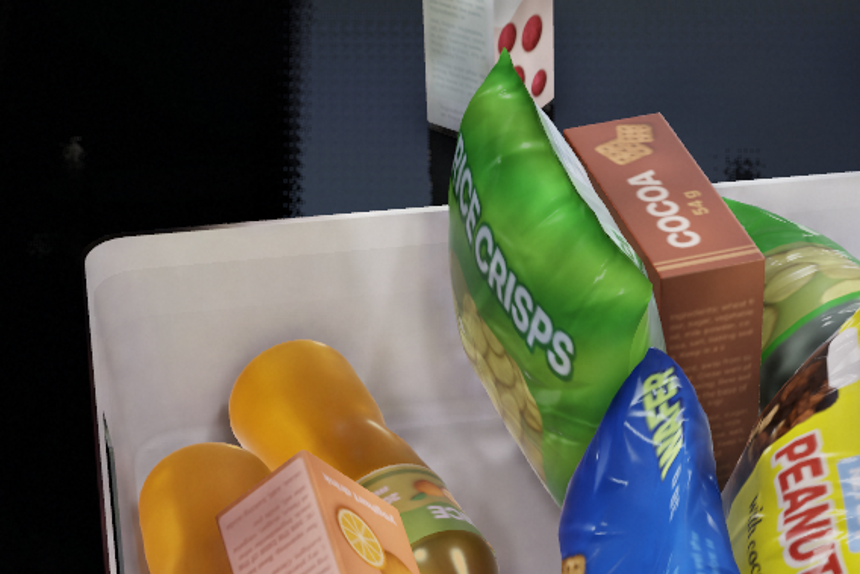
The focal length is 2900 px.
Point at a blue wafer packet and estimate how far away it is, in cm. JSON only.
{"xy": [623, 567], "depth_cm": 86.3}
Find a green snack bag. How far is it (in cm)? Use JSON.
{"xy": [521, 333], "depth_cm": 91.3}
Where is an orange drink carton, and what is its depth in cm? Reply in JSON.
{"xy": [308, 536], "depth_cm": 87.5}
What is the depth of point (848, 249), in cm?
104.3
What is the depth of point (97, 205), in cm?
118.4
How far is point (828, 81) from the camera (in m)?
1.260
